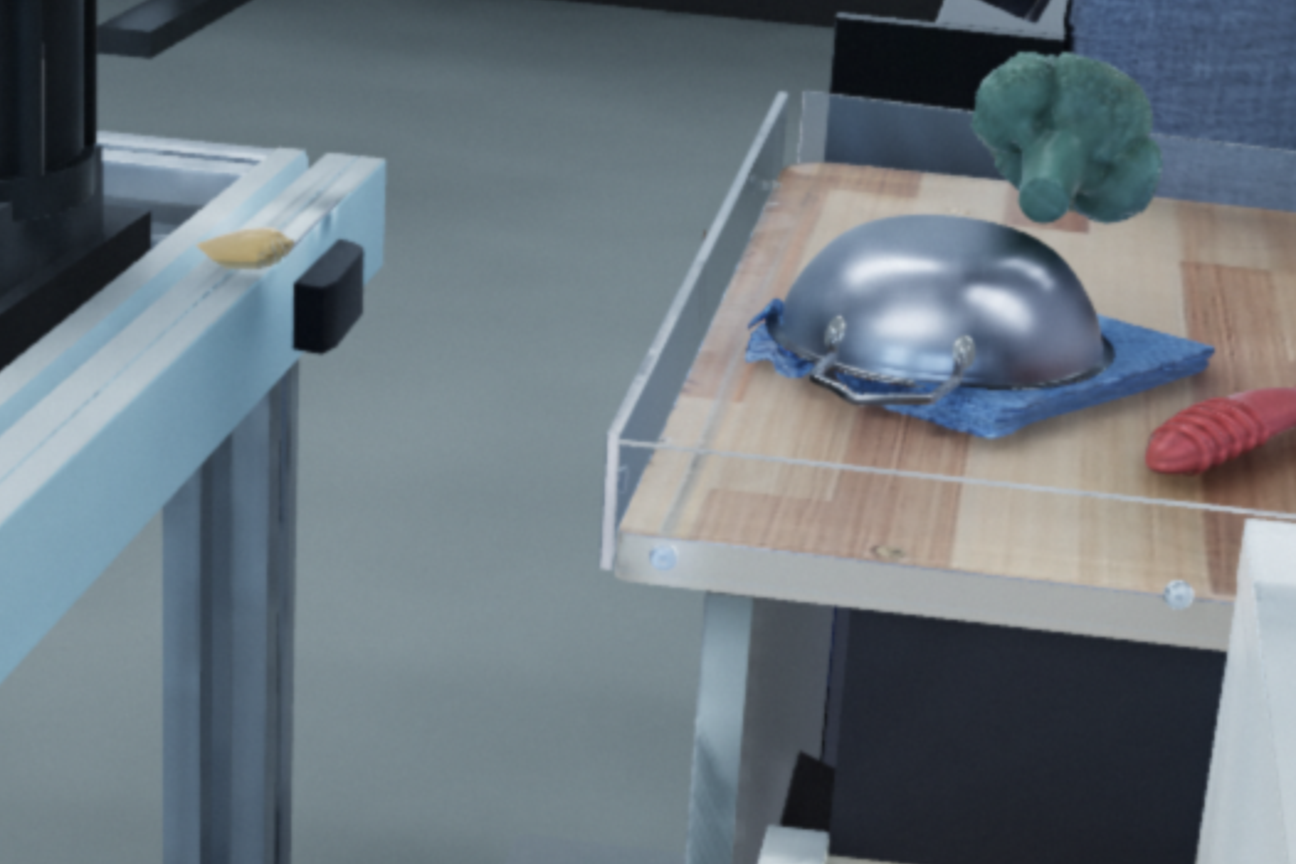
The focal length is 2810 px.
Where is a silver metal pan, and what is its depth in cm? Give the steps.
Location: (996, 287)
Opposite edges: (767, 328), (1083, 287)
Size in pixels = √((1083 − 767)² + (328 − 287)²) = 319 px
True size ≈ 8.8 cm
Distance from the camera = focal length × true size ÷ size in pixels = 2810 × 8.8 ÷ 319 = 77.5 cm
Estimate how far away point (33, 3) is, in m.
0.747
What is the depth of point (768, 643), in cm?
73.2
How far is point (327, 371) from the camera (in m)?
2.420
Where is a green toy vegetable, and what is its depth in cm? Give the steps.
Location: (1094, 151)
Opposite edges: (977, 138), (1147, 138)
Size in pixels = 1147 − 977 = 170 px
True size ≈ 4.8 cm
Distance from the camera = focal length × true size ÷ size in pixels = 2810 × 4.8 ÷ 170 = 79.3 cm
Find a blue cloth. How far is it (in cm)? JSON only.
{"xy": [1171, 359], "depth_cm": 79.0}
